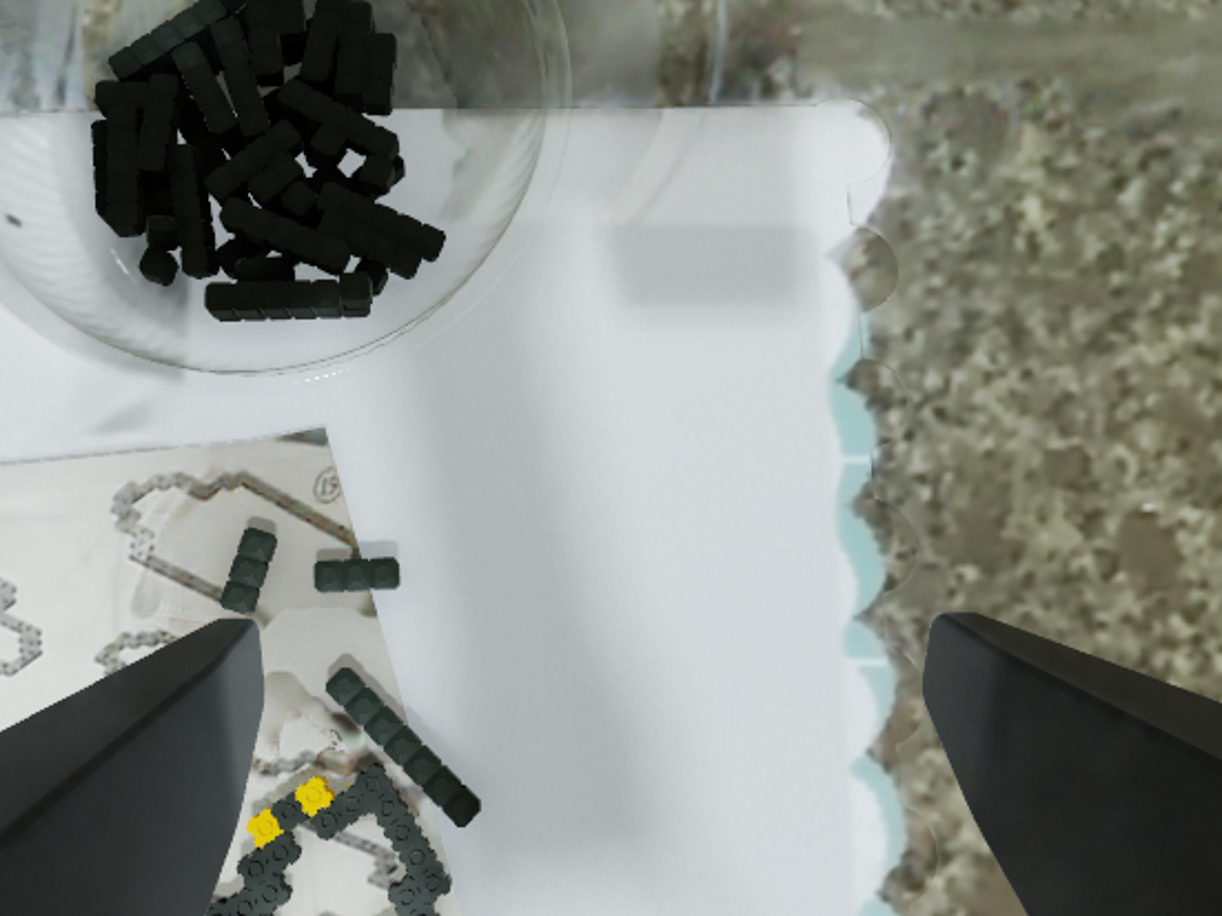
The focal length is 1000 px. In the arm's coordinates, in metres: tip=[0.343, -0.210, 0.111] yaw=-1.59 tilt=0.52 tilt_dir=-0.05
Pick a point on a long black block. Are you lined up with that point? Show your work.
Long black block: pixel (258, 5)
Where the gripper would land: (522, 661)
Error right in the image: about -0.077 m
Error up in the image: about 0.192 m
Image right, in the arm's axes = (cos(yaw), sin(yaw)) = (cos(-1.59), sin(-1.59)) = (-0.019, -1.000)
Image up, in the arm's axes = (-sin(yaw), cos(yaw)) = (1.000, -0.019)
Move = error right * image right + error up * image up = -0.077 * (-0.019, -1.000) + 0.192 * (1.000, -0.019) = (0.193, 0.073) m
New position = tip + move = (0.343, -0.210) + (0.193, 0.073) = (0.536, -0.137) m
Length of the move = sqrt(0.193^2 + 0.073^2) = 0.206 m
Lined up (within 0.02 m)? 0.206 >= 0.02, so no
